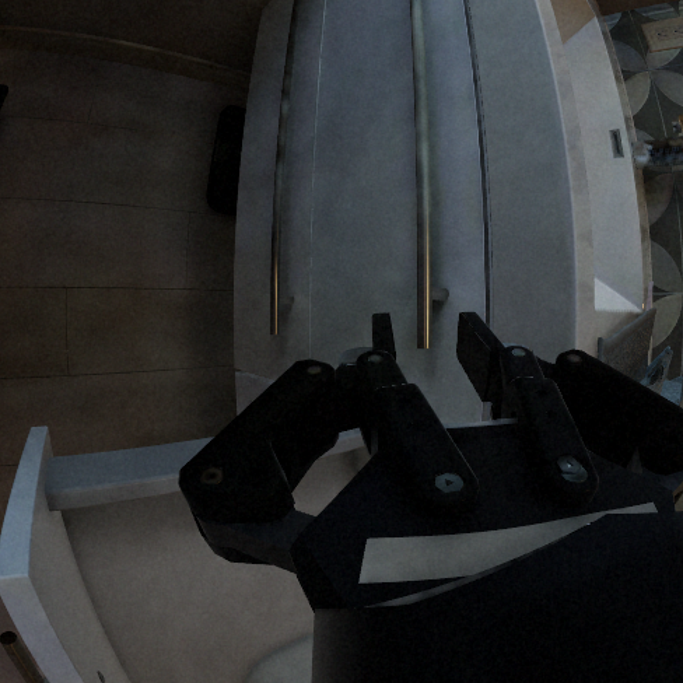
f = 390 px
As the crow flies, the drawer seen at (261, 322) to pixel (67, 414) is 23in.
Going straight from pixel (312, 343) to pixel (170, 125) covers 31in.
Seen from the camera, pixel (97, 442) lies further off than pixel (287, 104) by about 13in.
In camera coordinates, the drawer seen at (261, 322) has a depth of 23in.
